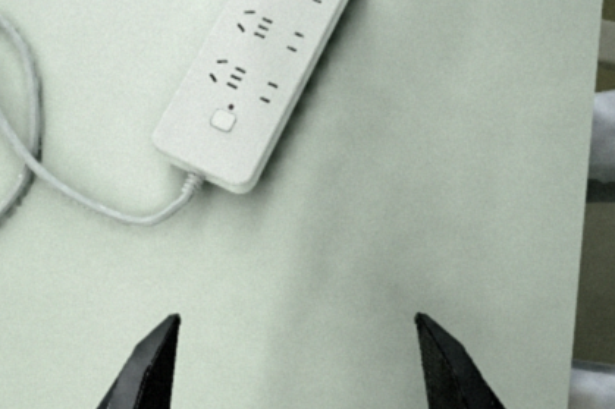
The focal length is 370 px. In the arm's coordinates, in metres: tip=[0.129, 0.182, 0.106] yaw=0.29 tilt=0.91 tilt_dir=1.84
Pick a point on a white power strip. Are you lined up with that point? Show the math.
White power strip: at (278, 49)
Where the gripper would land if lowered straight down: (290, 299)
Gap right in the picture: about -0.009 m
Gap up in the picture: about 0.160 m
Picture right, in the arm's axes = (cos(yaw), sin(yaw)) = (cos(0.29), sin(0.29)) = (0.958, 0.286)
Picture up, in the arm's axes = (-sin(yaw), cos(yaw)) = (-0.286, 0.958)
Move = gap right * picture right + gap up * picture up = -0.009 * (0.958, 0.286) + 0.160 * (-0.286, 0.958) = (-0.054, 0.151) m
Goal = tip + move = (0.129, 0.182) + (-0.054, 0.151) = (0.075, 0.333) m
Length of the move = sqrt((-0.054)^2 + 0.151^2) = 0.160 m
Lined up (within 0.02 m)? 0.160 >= 0.02, so no
